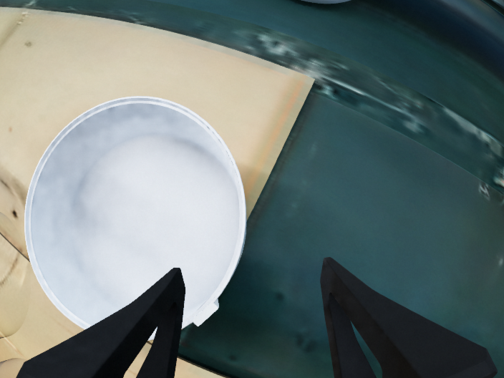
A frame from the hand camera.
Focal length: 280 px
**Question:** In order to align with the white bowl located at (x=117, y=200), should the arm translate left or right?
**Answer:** left

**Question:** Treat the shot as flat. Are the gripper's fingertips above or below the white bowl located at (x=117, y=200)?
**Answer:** below

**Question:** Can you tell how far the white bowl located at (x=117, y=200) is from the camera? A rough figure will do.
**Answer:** 25 cm

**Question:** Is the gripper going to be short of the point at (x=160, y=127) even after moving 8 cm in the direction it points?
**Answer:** yes

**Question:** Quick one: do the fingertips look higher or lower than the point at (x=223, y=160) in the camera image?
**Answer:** lower

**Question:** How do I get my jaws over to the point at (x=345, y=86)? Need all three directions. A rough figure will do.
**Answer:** right 10 cm, up 5 cm, forward 21 cm

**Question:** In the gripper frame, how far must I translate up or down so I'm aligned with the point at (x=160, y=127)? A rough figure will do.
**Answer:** up 2 cm

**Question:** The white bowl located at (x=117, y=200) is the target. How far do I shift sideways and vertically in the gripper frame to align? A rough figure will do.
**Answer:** left 13 cm, down 4 cm

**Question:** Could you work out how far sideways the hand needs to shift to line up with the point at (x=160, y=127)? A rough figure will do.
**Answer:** left 8 cm

